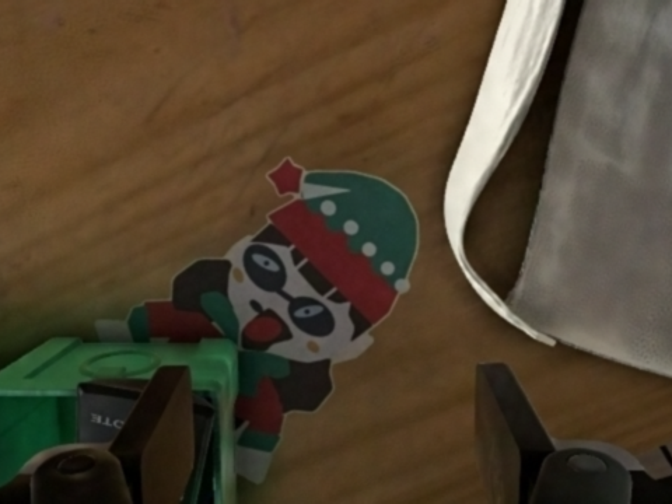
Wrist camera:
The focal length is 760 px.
* **distance camera to the spot at (179, 51):** 261 mm
* **camera-nearest of the spot at (552, 475) and the spot at (245, 272):** the spot at (552, 475)
* **line length the spot at (179, 51) to the spot at (552, 475):** 205 mm
* **the spot at (457, 478) z distance from camera:** 296 mm
* **the spot at (536, 62) depth from viewpoint:** 244 mm
* **the spot at (0, 308) camera depth:** 281 mm
* **Distance (the spot at (457, 478), the spot at (536, 62)):** 159 mm
* **the spot at (304, 25) distance from lens:** 259 mm
